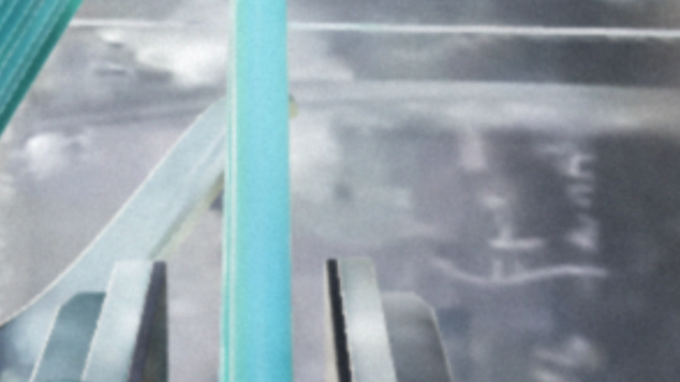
between the green hanger @ [253, 140] and the point at [424, 371] which is further from camera
The green hanger @ [253, 140].
between the point at [285, 137] and the point at [174, 204] which is further from camera
The point at [174, 204].
between the point at [156, 202] and the point at [271, 262] which is further from camera
The point at [156, 202].
